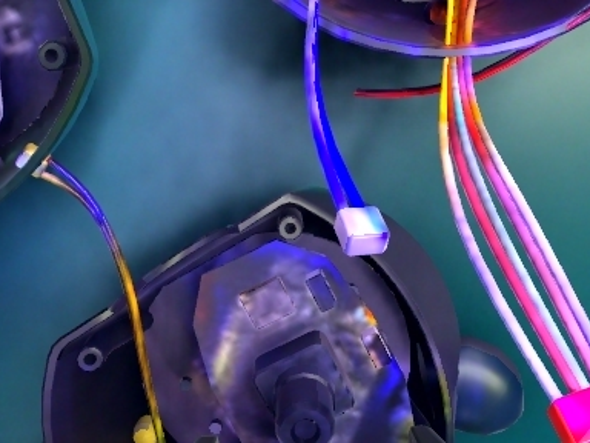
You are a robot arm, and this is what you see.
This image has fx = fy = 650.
### What's the planar correction from the current tool axis to point column 114, row 197 (inches)? Roughly is fine. Answer in JSON. Use signs: + is right and down.
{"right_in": -2, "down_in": -1}

### How far ahead, along the approach direction, is point column 106, row 5 from the gripper fingers (inches)? Roughly is fine. Answer in JSON.
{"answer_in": 3}

### Please report the left/right offset of point column 106, row 5 from the gripper. In inches, please. Roughly is fine. Answer in JSON. Positive means right.
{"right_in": -2}

